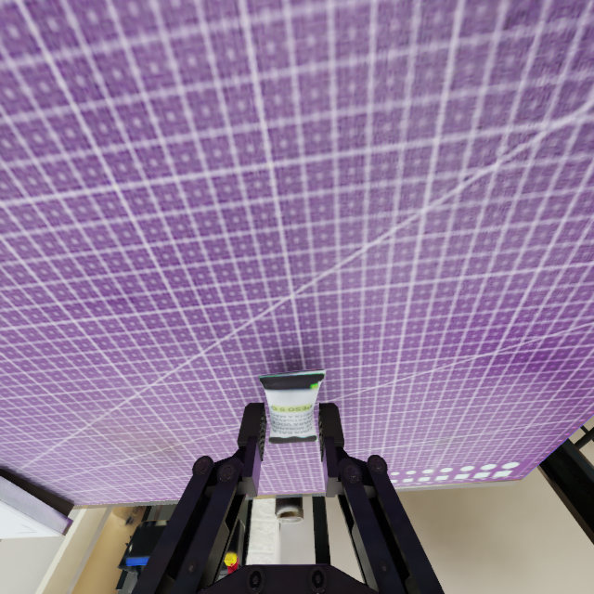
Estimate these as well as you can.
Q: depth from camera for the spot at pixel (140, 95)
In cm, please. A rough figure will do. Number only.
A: 6
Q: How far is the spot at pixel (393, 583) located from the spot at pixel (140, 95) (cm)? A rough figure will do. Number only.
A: 15
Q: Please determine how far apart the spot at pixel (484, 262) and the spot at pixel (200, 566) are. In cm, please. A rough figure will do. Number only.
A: 14
